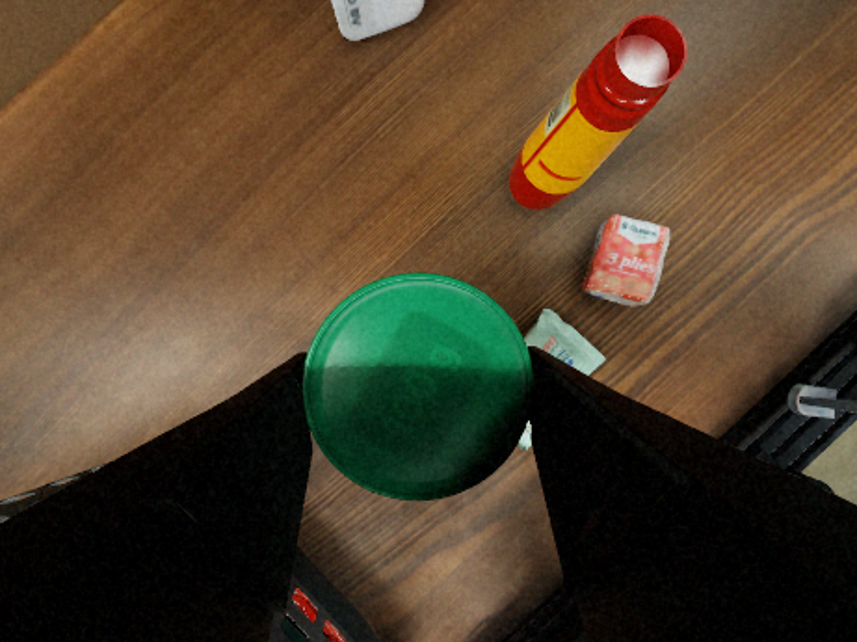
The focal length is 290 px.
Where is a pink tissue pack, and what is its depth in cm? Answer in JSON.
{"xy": [619, 263], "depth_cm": 26.7}
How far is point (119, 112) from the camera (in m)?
0.294
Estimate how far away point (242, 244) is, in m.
0.294
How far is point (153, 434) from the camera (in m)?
0.292
